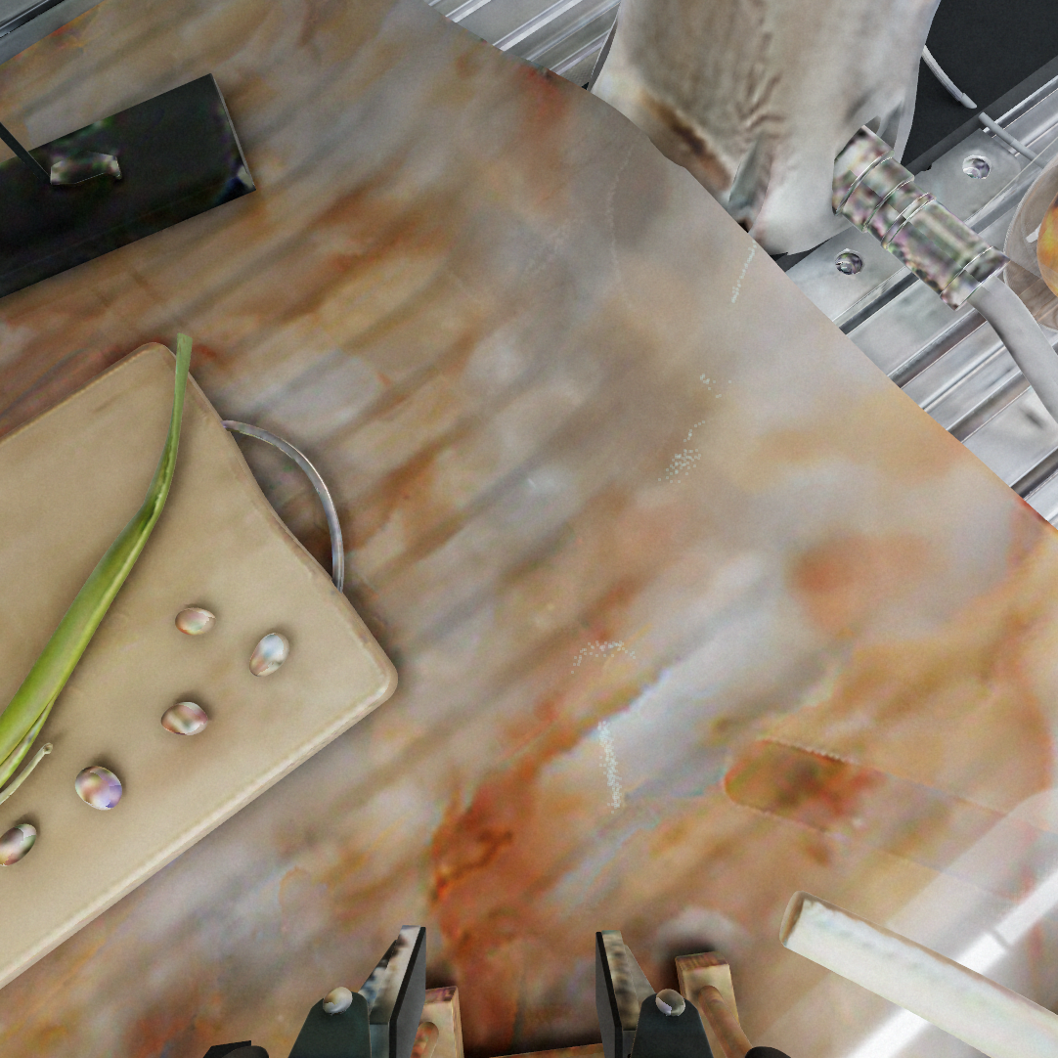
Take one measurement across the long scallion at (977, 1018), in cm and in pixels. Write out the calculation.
True span ~ 1.8 cm
Endpoints: (964, 1042), (998, 983)
Span in pixels = sqrt((998 - 964)**2 + (1042 - 983)**2) = 68 px
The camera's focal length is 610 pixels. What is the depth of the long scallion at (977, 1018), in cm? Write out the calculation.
Depth = focal length * true span / span in pixels = 610 * 1.8 / 68 = 16.1 cm
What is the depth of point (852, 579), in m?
0.286
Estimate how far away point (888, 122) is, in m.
0.275
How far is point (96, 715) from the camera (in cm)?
27.9
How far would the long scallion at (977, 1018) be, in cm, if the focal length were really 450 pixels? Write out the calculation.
Depth = focal length * true span / span in pixels = 450 * 1.8 / 68 = 11.9 cm
